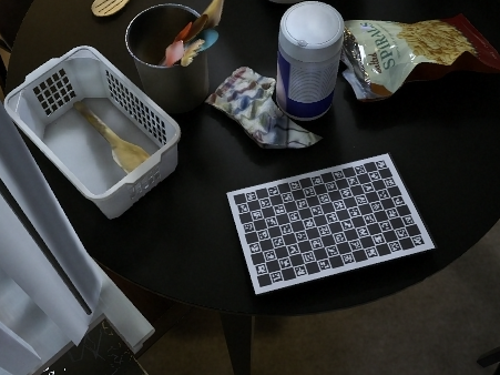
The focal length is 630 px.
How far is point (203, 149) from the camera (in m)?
1.167
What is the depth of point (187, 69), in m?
1.098
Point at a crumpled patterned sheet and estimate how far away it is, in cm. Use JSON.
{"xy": [247, 102], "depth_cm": 119.6}
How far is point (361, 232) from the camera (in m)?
1.050
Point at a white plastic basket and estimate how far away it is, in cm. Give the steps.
Pixel: (85, 144)
Edges: (38, 67), (156, 185)
Apparent size = sqrt((156 - 38)**2 + (185 - 67)**2) = 167 px
Physical size ~ 29.5 cm
Distance = focal length * physical size / apparent size = 630 * 29.5 / 167 = 111.3 cm
